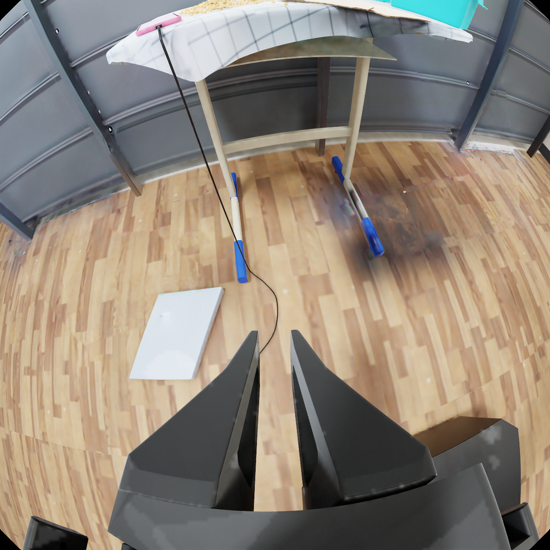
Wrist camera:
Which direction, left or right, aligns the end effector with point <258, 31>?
left
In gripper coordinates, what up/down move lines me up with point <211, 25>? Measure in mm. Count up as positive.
265
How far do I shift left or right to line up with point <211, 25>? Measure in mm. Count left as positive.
84
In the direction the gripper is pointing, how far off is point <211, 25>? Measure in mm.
302
